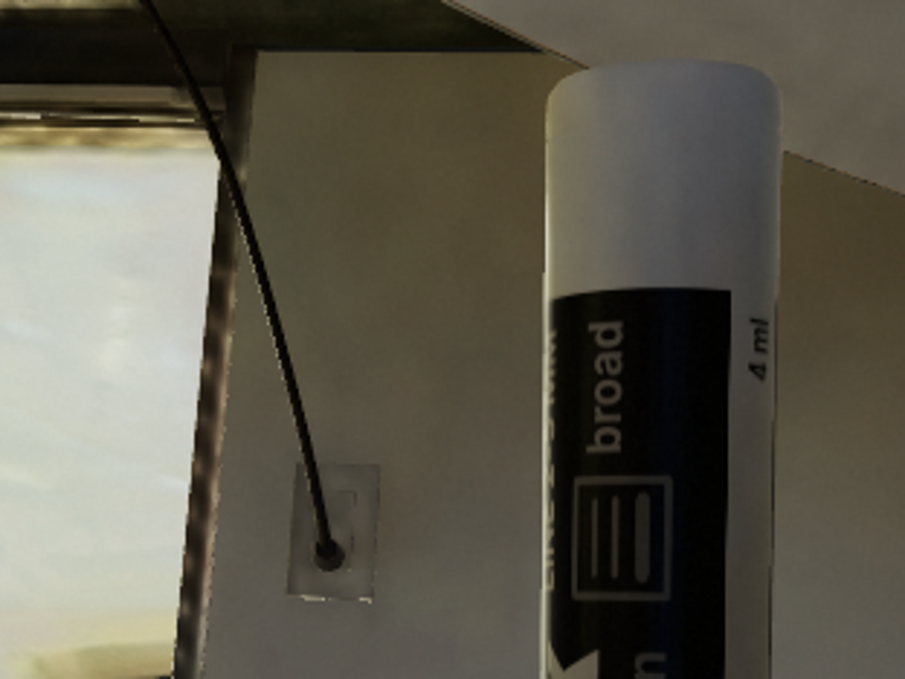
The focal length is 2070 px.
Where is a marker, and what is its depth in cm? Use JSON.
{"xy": [659, 332], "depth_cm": 15.6}
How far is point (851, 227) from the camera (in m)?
1.732
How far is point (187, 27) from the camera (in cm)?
183.5
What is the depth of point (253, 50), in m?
1.846
